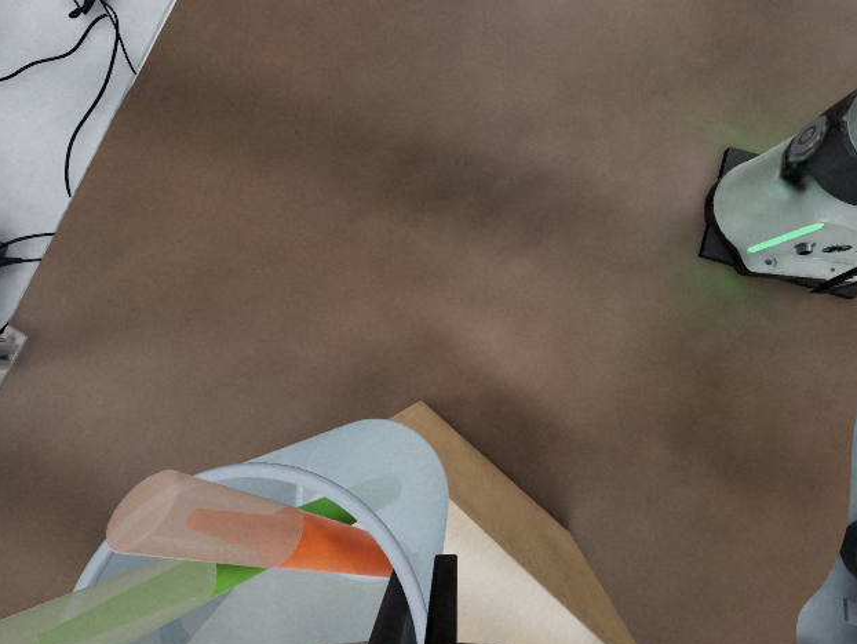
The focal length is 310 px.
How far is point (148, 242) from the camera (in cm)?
47.2
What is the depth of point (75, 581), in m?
0.41
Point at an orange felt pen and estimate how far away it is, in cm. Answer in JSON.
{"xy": [212, 519], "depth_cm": 6.6}
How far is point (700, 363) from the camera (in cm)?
41.7
